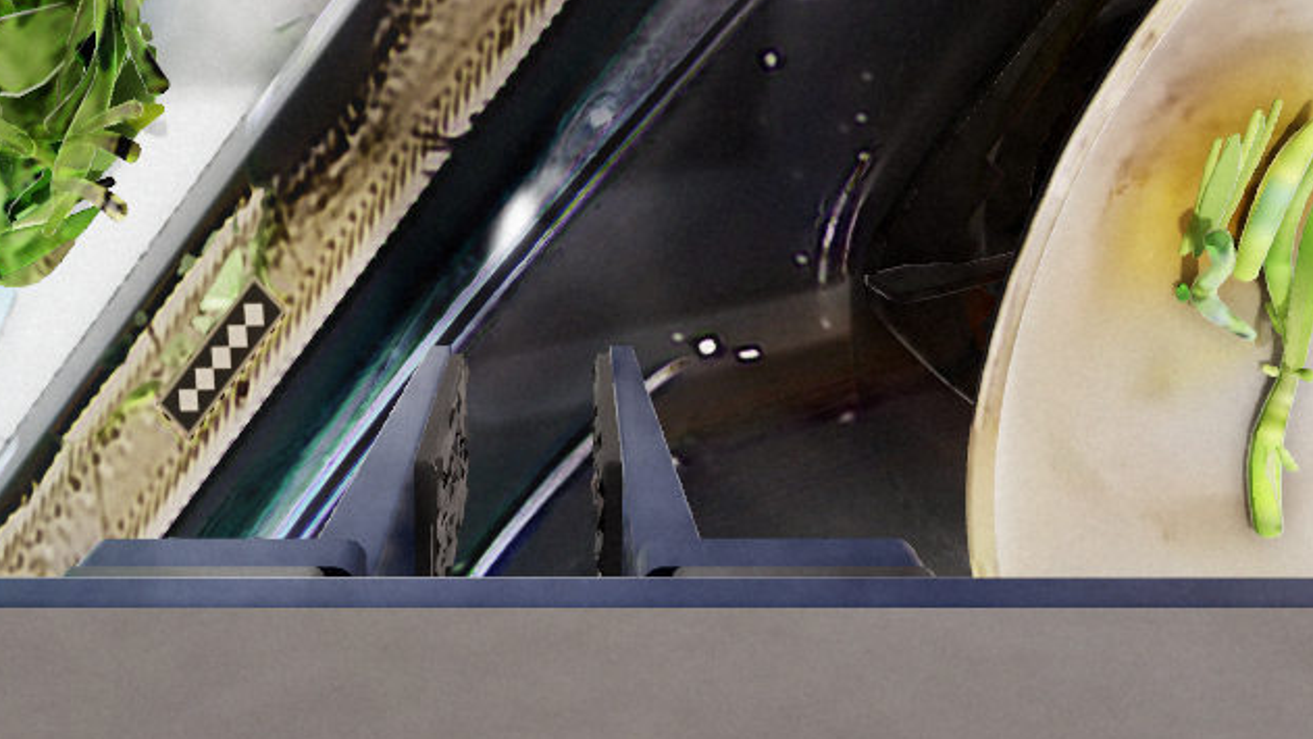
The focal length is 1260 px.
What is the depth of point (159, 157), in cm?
41.4
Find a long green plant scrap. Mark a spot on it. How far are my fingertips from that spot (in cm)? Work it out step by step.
Where the fingertips would meet: at (530, 425), depth ≈ 20.8 cm
Long green plant scrap: at (1266, 219), depth ≈ 37.4 cm
Forward = object depth - fingertip depth = 37.4 - 20.8 = 16.6 cm
Right of the fingertips ≈ 21.2 cm
Down from the fingertips ≈ -3.1 cm
Total distance = sqrt(forward^2 + right^2 + down^2) = sqrt(16.6^2 + 21.2^2 + (-3.1)^2) = 27.1 cm
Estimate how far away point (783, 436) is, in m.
0.380
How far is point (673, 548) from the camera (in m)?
0.118
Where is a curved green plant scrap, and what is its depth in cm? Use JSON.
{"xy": [1214, 240], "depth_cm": 35.6}
